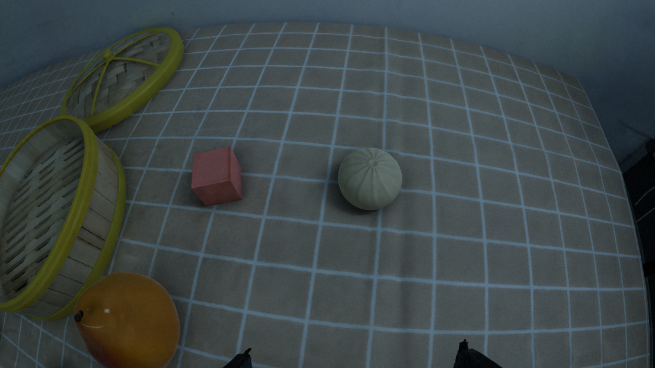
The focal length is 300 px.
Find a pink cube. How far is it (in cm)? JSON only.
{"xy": [208, 165], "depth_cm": 22.4}
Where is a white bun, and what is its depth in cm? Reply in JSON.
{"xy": [358, 179], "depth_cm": 21.9}
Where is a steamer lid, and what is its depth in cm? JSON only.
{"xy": [111, 95], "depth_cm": 28.2}
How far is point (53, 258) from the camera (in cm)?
16.2
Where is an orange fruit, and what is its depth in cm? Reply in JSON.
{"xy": [106, 311], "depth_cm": 13.1}
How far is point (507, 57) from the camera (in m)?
0.34
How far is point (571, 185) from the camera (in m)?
0.26
